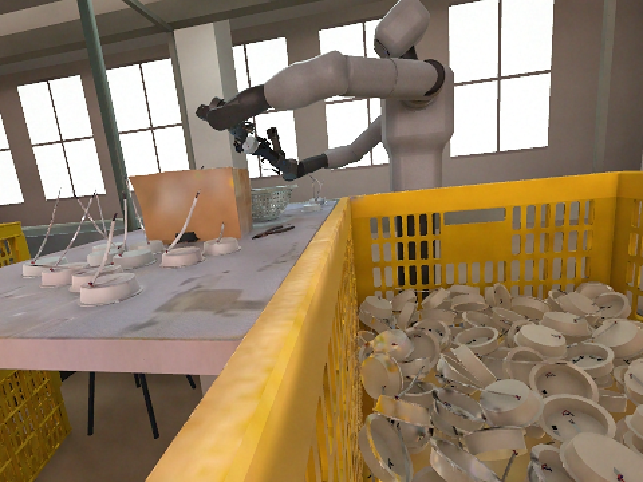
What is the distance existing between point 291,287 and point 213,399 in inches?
3.50

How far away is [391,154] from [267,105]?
0.453 metres

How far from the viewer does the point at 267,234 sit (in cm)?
71.3

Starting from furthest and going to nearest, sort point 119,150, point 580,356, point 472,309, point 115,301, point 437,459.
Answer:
point 119,150 > point 472,309 > point 580,356 > point 115,301 > point 437,459

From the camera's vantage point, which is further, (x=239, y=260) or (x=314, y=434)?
(x=239, y=260)

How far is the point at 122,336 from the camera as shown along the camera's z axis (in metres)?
0.277

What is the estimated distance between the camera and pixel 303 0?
6.140 feet

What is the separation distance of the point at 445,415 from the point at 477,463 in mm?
65

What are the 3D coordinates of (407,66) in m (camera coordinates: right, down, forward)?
(0.196, -0.405, 0.761)

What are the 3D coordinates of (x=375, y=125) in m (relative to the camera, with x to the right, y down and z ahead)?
(0.215, -0.475, 1.337)

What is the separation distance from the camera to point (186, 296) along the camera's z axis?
36.7 centimetres

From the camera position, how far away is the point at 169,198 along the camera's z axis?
2.218 ft

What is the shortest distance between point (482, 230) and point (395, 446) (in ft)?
1.761

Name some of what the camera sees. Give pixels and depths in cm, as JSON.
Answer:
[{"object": "pale green basket", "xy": [273, 216], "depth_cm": 95.2}, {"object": "lamp housing", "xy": [217, 248], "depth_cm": 56.3}, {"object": "yellow crate", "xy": [283, 347], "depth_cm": 11.2}]

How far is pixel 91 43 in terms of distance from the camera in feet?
4.369

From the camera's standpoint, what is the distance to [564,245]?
0.750 m

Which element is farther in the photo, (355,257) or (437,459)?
(355,257)

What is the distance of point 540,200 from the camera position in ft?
2.412
